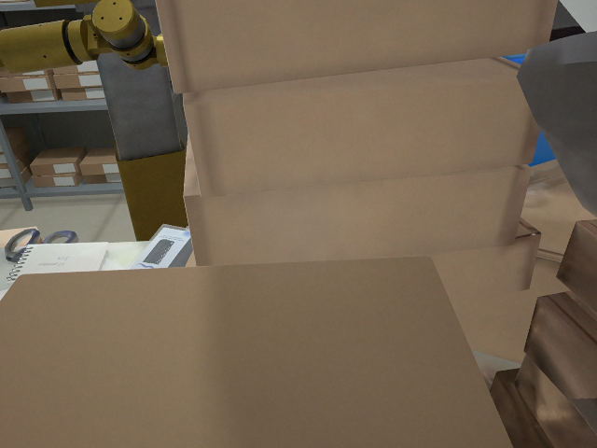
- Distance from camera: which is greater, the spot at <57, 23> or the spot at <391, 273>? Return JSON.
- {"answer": "spot at <57, 23>"}
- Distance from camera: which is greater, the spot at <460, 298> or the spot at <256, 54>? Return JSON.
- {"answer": "spot at <460, 298>"}
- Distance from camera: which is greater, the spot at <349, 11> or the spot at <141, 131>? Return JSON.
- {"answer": "spot at <141, 131>"}
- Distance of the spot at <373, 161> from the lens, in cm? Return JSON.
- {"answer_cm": 30.6}
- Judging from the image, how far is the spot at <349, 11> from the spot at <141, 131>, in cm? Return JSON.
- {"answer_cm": 94.5}
